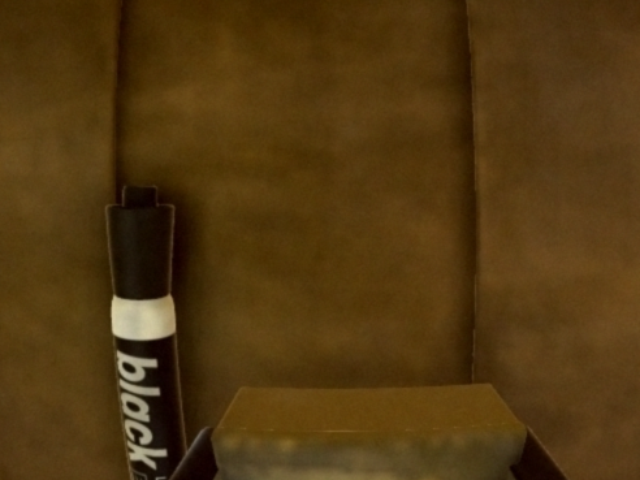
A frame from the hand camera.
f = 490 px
range to the black dry erase marker @ (135, 368): 11.7 cm
point (453, 29) distance from viewpoint: 12.0 cm
distance camera to point (540, 98): 11.5 cm
viewer distance to point (316, 129): 12.7 cm
depth at point (520, 46): 11.4 cm
depth at point (334, 424): 6.6 cm
camera range to point (461, 107): 12.2 cm
point (560, 435) distance from viewpoint: 12.4 cm
